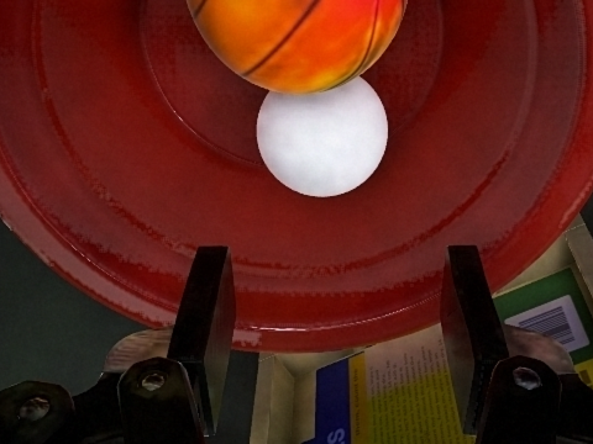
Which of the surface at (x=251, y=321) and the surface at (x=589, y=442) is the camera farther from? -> the surface at (x=251, y=321)
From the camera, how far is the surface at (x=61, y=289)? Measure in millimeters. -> 283 mm
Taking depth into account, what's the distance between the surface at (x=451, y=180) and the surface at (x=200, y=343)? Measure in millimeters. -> 114 mm
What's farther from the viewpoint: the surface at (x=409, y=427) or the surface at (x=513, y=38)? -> the surface at (x=409, y=427)
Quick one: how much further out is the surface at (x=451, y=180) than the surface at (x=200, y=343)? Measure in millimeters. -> 85 mm
